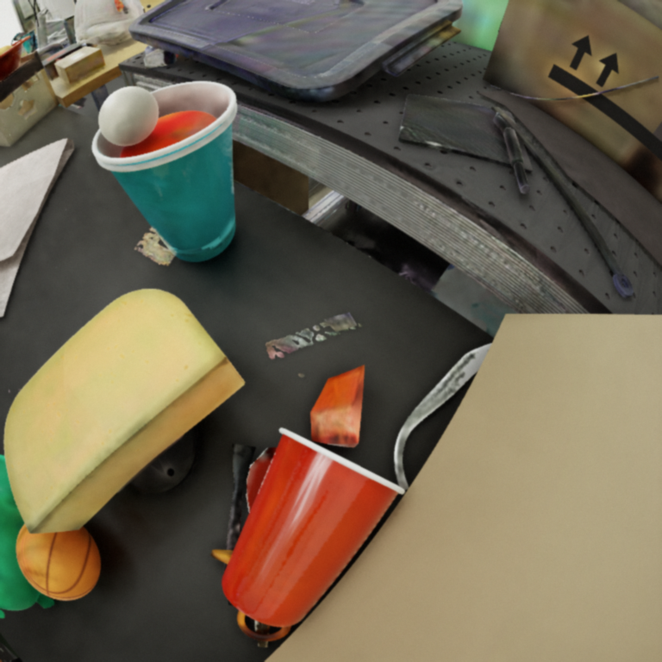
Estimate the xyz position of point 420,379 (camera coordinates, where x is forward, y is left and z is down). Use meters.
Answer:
(0.227, -0.062, 0.034)

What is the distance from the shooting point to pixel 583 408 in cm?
13.5

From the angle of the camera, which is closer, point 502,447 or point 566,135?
point 502,447

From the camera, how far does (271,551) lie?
0.126 meters

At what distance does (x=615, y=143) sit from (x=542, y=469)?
0.352m

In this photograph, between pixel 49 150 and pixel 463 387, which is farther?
pixel 49 150

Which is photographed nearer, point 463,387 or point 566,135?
point 463,387

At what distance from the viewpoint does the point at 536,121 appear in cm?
25.1

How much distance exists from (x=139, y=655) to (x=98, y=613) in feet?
0.138

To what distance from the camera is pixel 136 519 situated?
0.575ft

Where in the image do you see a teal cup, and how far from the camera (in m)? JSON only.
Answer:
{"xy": [202, 228], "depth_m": 0.219}

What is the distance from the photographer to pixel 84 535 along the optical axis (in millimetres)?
144

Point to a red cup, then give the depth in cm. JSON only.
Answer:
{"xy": [321, 535], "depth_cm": 12.7}

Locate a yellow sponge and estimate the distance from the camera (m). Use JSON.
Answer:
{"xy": [133, 417], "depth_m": 0.129}

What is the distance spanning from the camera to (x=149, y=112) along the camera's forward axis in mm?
150

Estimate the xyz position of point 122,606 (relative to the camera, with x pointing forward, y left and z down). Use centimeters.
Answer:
(14.5, 14.4, 19.1)

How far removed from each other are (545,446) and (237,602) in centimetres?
16.6

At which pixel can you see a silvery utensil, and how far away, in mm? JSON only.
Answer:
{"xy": [446, 390], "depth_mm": 219}

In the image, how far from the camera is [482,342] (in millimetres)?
242

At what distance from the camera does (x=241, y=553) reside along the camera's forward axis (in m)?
0.132

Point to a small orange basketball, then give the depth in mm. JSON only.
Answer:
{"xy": [70, 556], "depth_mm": 122}

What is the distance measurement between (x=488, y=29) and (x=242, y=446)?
626 mm
